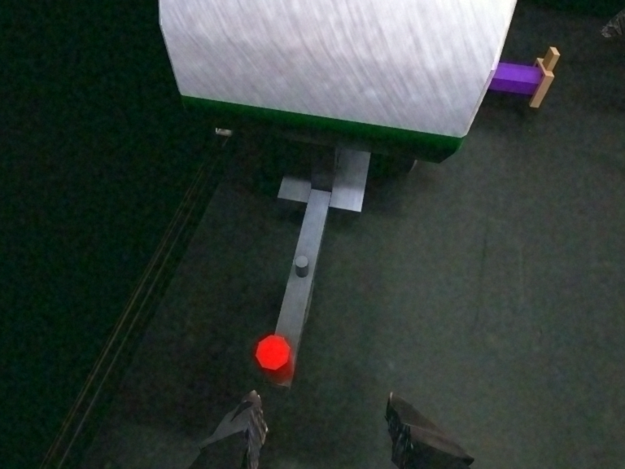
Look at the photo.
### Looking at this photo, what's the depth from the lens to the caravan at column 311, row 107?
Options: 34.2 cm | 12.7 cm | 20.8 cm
20.8 cm

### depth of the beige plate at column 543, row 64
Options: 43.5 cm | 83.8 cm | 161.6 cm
43.5 cm

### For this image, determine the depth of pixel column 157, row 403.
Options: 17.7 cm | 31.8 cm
31.8 cm

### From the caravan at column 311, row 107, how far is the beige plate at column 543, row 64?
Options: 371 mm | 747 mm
371 mm

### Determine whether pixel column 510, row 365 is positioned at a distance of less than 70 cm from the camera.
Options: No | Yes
Yes

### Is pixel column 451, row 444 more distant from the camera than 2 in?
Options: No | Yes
Yes

